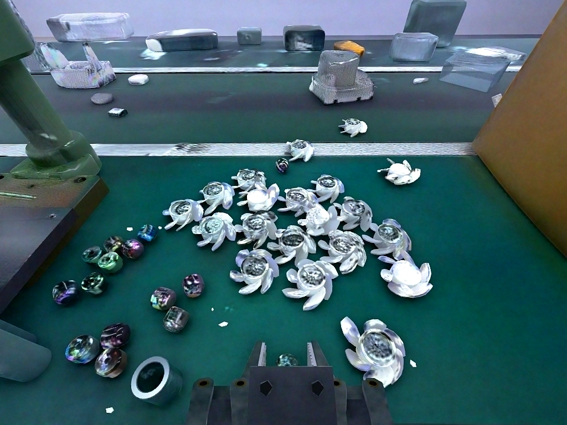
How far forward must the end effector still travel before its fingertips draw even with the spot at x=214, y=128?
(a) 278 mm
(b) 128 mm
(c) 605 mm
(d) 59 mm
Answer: (a)
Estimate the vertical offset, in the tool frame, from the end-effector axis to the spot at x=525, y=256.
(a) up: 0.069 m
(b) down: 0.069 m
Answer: (a)
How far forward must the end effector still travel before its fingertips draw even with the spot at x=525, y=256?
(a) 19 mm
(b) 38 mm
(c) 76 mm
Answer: (c)
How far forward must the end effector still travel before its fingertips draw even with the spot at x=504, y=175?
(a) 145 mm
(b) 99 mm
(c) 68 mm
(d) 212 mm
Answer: (a)
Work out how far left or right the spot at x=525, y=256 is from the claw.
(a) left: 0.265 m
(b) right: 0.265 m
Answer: (b)
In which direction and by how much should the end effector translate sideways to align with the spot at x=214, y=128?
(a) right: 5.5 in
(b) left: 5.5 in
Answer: (b)
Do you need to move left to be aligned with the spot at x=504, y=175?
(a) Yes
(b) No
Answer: (b)
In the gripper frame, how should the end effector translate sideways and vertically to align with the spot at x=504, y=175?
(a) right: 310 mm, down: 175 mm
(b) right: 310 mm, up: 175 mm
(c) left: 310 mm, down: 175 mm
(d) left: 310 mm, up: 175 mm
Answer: (b)
